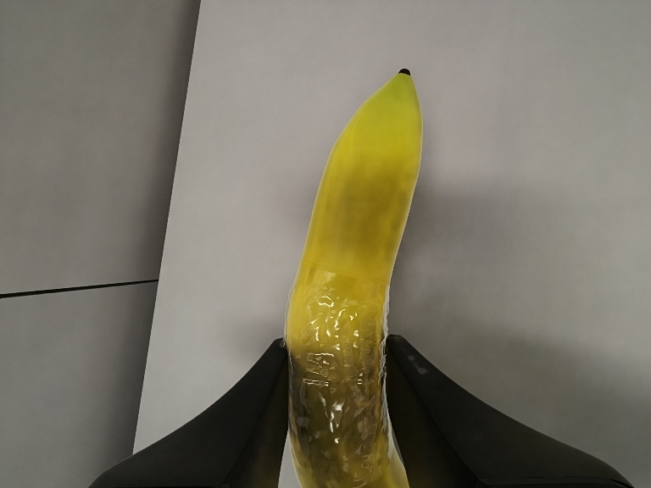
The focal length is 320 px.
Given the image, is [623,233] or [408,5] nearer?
[623,233]

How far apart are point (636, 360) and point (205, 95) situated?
0.844 ft

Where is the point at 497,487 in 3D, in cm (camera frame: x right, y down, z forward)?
(2.4, 3.4, 4.4)

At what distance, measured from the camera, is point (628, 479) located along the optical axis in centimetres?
13.8

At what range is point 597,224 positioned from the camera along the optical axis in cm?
14.4

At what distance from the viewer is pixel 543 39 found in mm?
151

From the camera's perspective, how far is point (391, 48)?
0.550 feet

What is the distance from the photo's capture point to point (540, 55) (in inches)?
5.95

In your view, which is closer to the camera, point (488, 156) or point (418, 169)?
point (418, 169)

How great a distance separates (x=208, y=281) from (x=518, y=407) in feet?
0.568

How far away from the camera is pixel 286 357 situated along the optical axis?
0.334ft

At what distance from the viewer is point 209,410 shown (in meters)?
0.072

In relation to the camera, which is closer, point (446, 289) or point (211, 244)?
point (446, 289)

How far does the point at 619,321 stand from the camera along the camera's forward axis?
14.0cm

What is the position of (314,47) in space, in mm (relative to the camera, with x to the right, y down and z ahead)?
(-6, -110, 178)

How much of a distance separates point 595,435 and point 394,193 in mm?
147

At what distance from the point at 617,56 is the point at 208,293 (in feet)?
0.774

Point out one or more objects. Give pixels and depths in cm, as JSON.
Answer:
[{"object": "yellow banana", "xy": [353, 274], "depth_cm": 9.9}]
